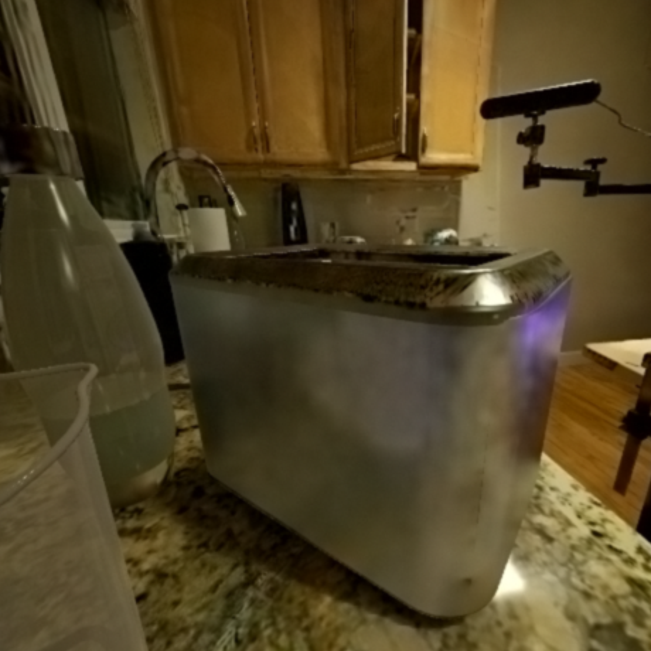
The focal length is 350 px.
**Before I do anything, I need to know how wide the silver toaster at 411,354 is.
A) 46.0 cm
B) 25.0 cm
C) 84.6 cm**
B

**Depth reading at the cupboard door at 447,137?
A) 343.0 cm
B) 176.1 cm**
B

